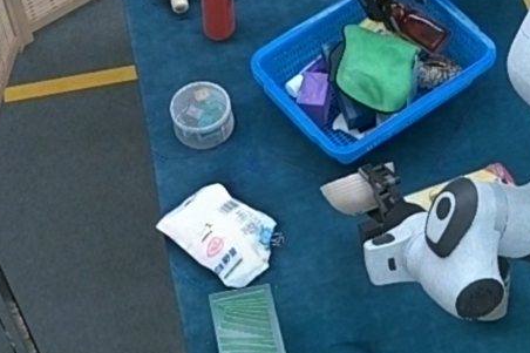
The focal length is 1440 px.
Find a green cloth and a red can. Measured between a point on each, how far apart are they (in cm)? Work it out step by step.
Green cloth: pixel (374, 76), depth ≈ 238.4 cm
Red can: pixel (217, 18), depth ≈ 257.0 cm
Gap across the image ≈ 27.4 cm
Depth gap = 257.0 - 238.4 = 18.6 cm
Distance = √(gap across the image² + depth gap²) = √(27.4² + 18.6²) = 33.1 cm
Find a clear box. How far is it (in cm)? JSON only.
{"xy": [239, 310], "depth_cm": 217.3}
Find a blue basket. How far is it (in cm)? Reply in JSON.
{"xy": [403, 119], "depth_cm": 234.3}
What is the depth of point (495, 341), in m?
2.191
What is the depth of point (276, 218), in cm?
237.7
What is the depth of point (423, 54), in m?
2.534
